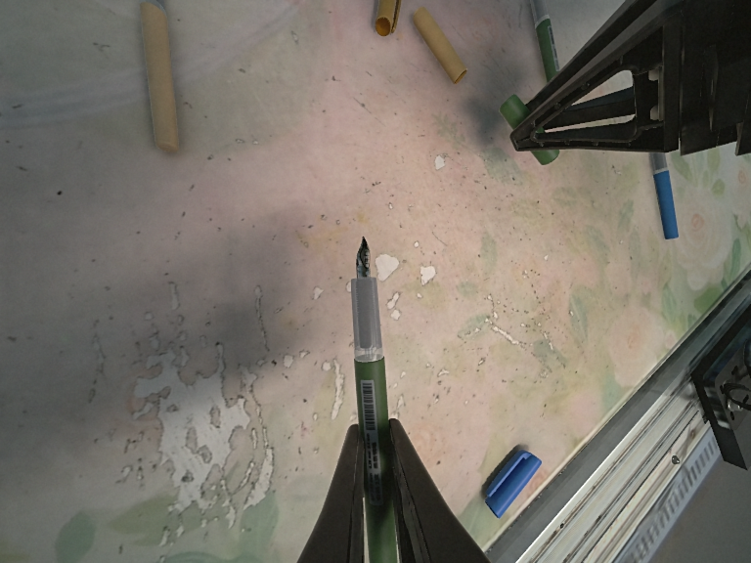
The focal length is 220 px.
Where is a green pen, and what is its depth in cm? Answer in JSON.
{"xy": [376, 471], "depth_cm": 7.8}
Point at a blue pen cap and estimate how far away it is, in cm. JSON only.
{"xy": [524, 470], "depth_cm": 18.6}
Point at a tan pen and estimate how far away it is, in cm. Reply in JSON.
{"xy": [159, 52], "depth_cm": 12.8}
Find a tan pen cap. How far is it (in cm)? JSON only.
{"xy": [435, 44], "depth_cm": 18.1}
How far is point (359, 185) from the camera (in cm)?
16.8
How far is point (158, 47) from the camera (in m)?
0.127
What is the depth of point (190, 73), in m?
0.140
